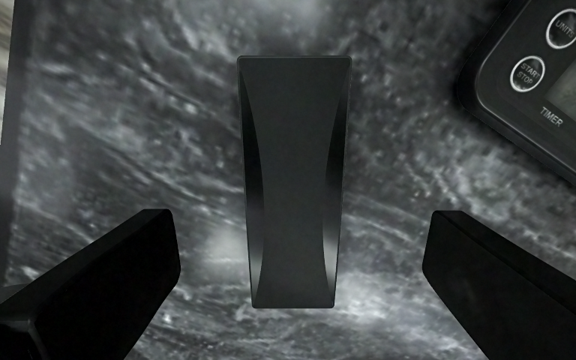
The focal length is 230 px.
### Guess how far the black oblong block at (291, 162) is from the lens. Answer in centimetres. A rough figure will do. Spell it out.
Ten centimetres.

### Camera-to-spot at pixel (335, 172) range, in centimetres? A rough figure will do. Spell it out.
Ten centimetres.

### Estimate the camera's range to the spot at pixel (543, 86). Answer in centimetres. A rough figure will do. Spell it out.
Ten centimetres.

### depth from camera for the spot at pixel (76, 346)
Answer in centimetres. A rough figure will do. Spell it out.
Four centimetres.

